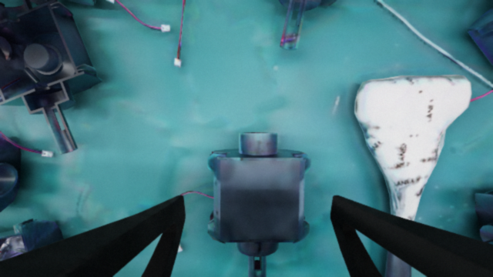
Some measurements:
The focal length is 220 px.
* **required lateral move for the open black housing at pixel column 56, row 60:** left
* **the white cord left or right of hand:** right
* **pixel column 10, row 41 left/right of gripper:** left
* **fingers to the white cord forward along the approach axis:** 10.6 cm
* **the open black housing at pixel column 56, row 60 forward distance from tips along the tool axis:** 8.3 cm
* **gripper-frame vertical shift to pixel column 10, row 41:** 8.9 cm up
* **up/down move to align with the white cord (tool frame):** 10.1 cm up
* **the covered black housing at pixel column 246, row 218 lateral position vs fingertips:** 0.6 cm to the left
